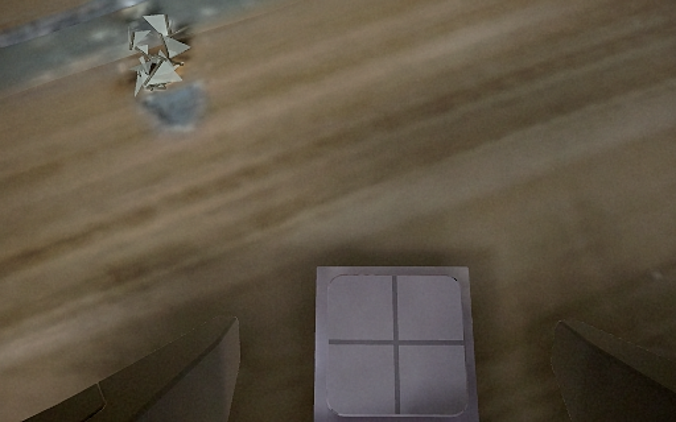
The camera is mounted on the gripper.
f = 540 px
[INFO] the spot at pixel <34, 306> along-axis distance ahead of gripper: 1.9 cm
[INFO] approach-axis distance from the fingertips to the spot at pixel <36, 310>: 1.8 cm
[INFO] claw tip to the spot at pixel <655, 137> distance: 9.1 cm
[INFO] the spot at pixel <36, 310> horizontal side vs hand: left
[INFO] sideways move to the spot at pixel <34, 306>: left 8.5 cm
